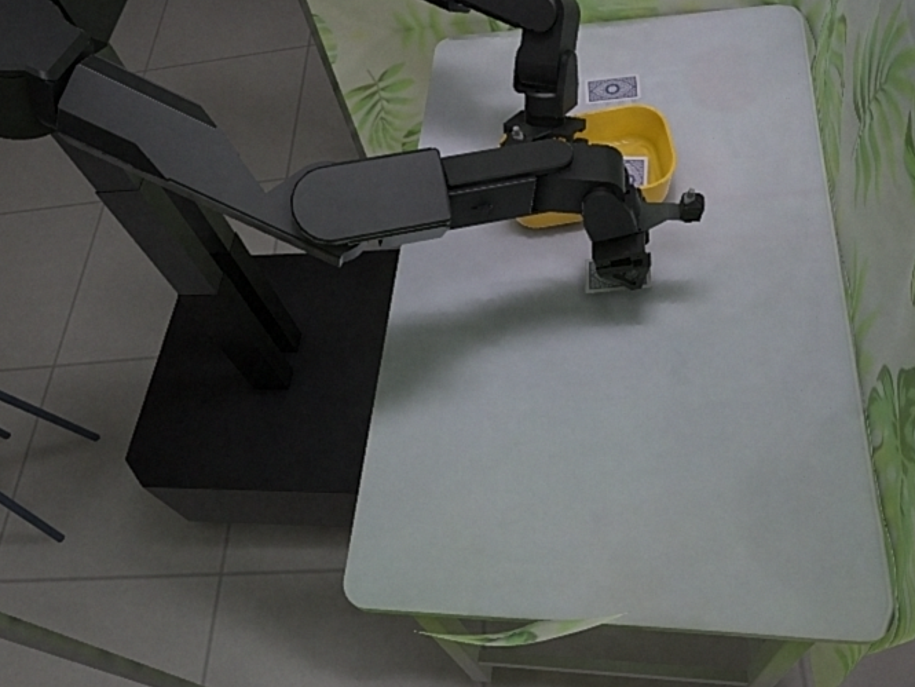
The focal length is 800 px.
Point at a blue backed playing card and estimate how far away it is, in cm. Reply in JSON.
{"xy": [625, 91], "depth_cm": 126.8}
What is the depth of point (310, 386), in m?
1.712
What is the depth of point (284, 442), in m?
1.655
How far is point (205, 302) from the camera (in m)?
1.444
